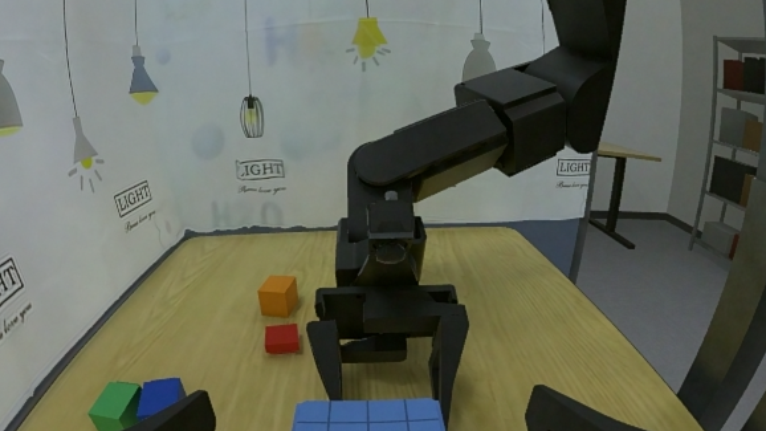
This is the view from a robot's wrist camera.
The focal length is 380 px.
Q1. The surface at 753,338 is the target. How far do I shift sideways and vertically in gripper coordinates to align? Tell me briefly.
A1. You'd move 35.9 cm to the right and 6.2 cm down.

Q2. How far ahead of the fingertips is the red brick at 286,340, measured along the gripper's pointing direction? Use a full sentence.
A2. The forward distance from the fingertips along the tool axis to the red brick at 286,340 is 20.8 cm.

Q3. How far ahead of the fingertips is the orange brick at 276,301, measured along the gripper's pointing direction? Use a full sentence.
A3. The forward distance from the fingertips along the tool axis to the orange brick at 276,301 is 26.9 cm.

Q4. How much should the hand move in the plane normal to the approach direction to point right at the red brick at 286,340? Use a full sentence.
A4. It's 7.2 cm to the left and 11.5 cm down in the gripper's frame.

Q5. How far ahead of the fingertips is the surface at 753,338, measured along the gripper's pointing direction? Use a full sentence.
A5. The forward distance from the fingertips along the tool axis to the surface at 753,338 is 8.5 cm.

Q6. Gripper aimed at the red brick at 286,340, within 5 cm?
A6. no

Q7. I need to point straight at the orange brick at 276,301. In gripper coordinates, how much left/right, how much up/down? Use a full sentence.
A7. Move the gripper 9.3 cm to the left and 10.6 cm down.

